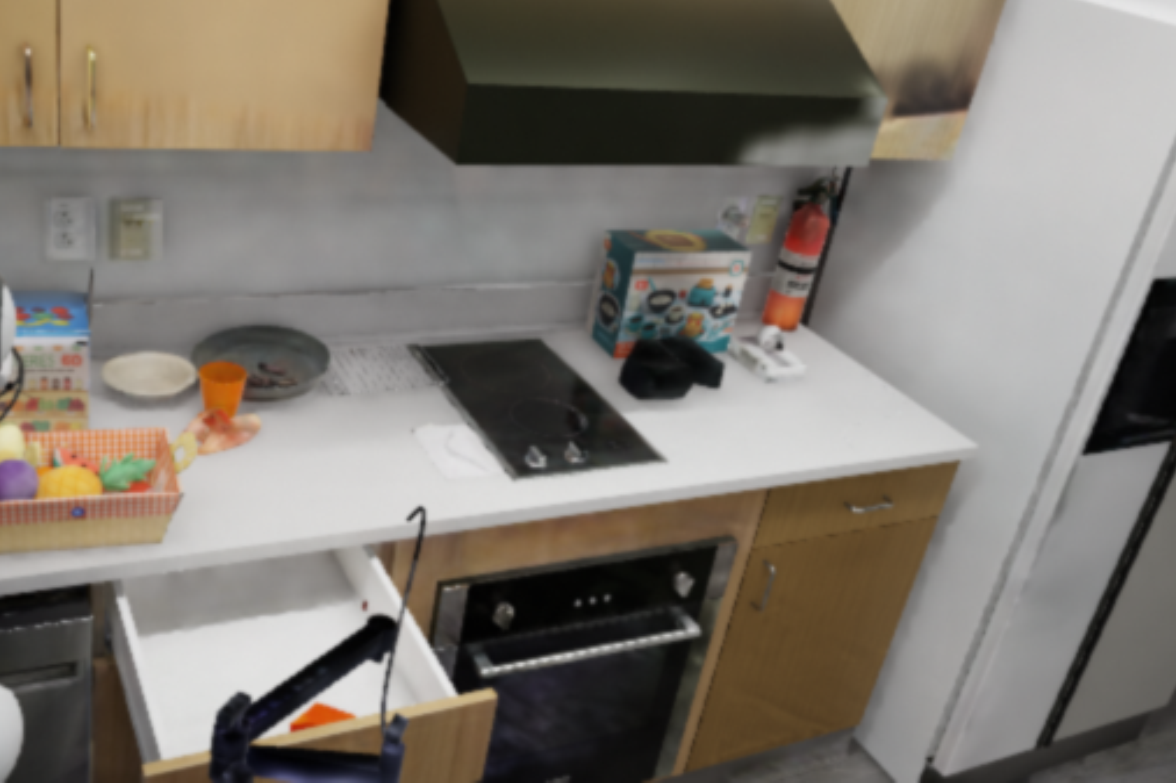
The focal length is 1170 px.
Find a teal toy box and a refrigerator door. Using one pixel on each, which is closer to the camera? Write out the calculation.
Teal toy box: pixel (686, 273), depth ≈ 241.0 cm
Refrigerator door: pixel (1151, 317), depth ≈ 211.0 cm
Compare the depths: 211.0 < 241.0
Closer to the camera: refrigerator door
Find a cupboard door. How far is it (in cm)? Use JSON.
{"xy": [819, 665], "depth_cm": 250.1}
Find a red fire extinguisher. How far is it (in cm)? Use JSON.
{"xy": [800, 261], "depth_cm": 263.2}
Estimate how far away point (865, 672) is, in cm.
259.3
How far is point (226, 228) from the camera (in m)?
2.133
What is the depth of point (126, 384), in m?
2.040
